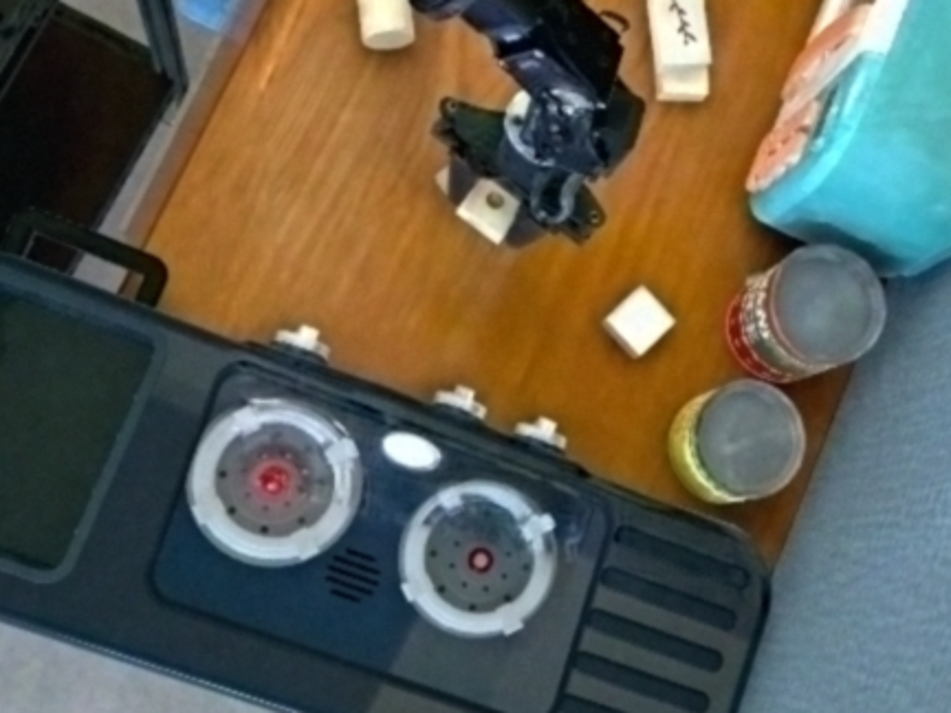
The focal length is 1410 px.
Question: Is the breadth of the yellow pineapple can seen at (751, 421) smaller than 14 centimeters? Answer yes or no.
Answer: Yes.

